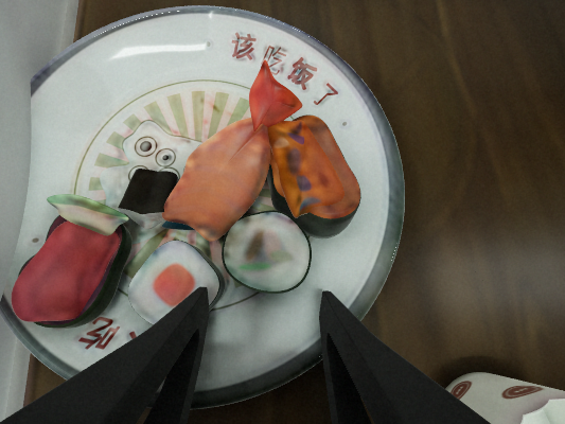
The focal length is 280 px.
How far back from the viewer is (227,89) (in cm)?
15.0

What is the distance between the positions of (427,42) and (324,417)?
21.7cm

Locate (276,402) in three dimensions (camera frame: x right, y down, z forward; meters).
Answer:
(-0.003, 0.086, 0.125)

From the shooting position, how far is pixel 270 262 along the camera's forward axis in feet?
0.377

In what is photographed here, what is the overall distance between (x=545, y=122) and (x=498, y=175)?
1.86 inches

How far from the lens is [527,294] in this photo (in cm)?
14.2

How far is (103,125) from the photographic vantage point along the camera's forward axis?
5.56 inches

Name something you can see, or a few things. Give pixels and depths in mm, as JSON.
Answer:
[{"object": "sushi roll", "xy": [263, 242], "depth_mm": 117}, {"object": "red tuna sushi", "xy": [80, 249], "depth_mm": 105}, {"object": "shrimp sushi", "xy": [228, 176], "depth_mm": 110}, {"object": "sushi boat", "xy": [314, 184], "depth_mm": 105}]

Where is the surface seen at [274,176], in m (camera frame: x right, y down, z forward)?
(-0.004, -0.015, 0.113)

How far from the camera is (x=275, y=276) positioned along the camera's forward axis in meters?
0.113

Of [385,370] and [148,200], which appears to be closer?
[385,370]

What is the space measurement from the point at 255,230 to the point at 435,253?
0.094m

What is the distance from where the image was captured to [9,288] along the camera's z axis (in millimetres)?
110

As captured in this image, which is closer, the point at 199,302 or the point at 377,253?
the point at 199,302

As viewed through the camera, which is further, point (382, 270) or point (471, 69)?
point (471, 69)

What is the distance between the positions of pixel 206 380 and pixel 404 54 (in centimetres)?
20.6

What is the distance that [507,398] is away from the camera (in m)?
0.101

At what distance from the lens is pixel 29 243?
0.119 meters
